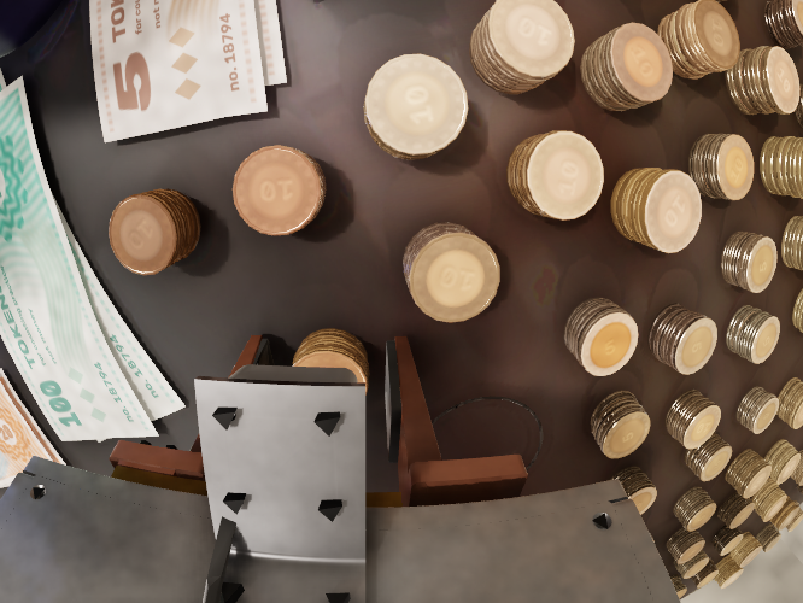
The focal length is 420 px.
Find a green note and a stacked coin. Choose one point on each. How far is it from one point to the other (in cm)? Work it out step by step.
Green note: at (65, 343), depth ≈ 14.7 cm
Stacked coin: at (470, 264), depth ≈ 12.1 cm
Offset across the image ≈ 16.7 cm
Depth offset = 14.7 − 12.1 = 2.6 cm
Distance = √(offset across the image² + depth offset²) = √(16.7² + 2.6²) = 16.9 cm
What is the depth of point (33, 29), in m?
0.113
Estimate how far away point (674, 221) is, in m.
0.115
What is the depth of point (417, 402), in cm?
11.4
